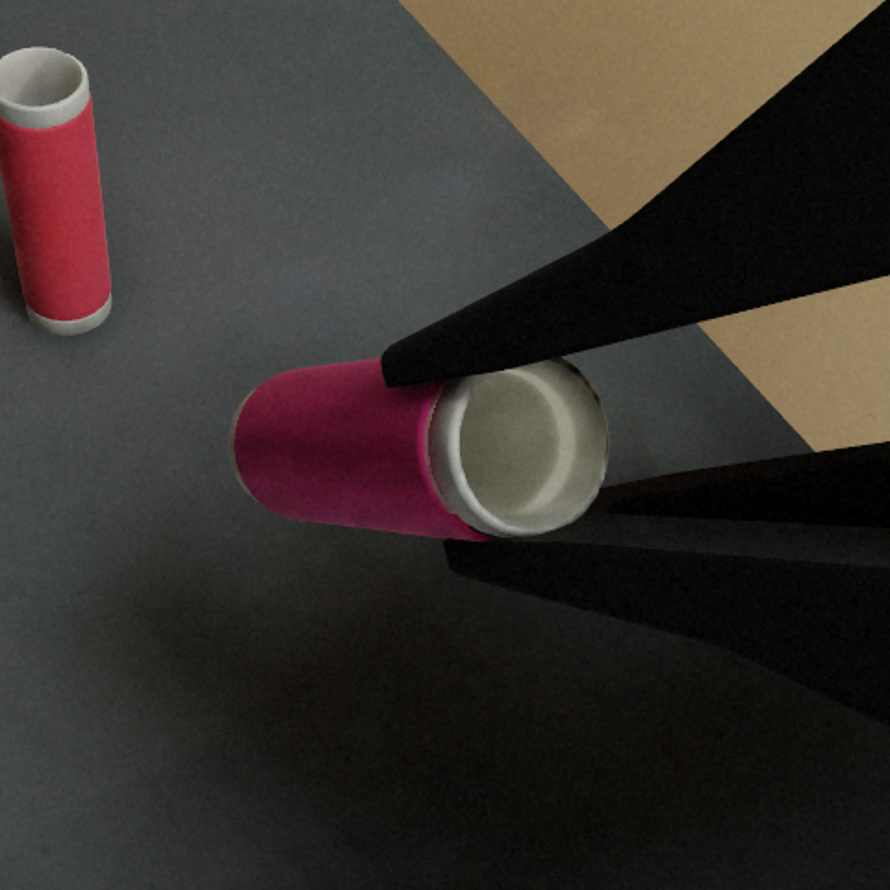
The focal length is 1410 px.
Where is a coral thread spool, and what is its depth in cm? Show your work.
Position in the image: (49, 182)
Opposite edges: (5, 198), (99, 183)
Span in pixels = √((99 − 5)² + (198 − 183)²) = 95 px
Real span ≈ 1.7 cm
Depth = focal length × real span ÷ span in pixels = 1410 × 1.7 ÷ 95 = 25.2 cm
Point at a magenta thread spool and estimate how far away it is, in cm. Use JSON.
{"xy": [366, 442], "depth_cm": 13.5}
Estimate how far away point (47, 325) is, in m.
0.279
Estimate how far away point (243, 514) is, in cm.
25.9
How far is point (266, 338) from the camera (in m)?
0.285
